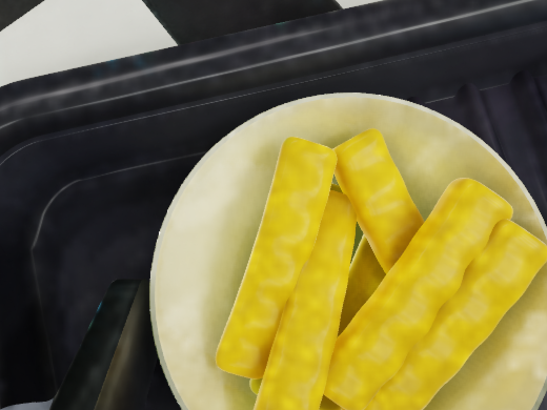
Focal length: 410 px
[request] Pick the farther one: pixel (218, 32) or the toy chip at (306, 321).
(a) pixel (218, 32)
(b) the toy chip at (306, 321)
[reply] a
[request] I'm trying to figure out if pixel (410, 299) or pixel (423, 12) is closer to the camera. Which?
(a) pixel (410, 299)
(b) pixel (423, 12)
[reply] a
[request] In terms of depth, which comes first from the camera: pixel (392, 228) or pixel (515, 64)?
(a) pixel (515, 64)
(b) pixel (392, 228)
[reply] b
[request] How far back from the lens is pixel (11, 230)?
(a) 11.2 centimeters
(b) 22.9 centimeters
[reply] a
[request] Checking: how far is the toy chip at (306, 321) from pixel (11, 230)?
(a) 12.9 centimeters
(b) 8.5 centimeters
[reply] b
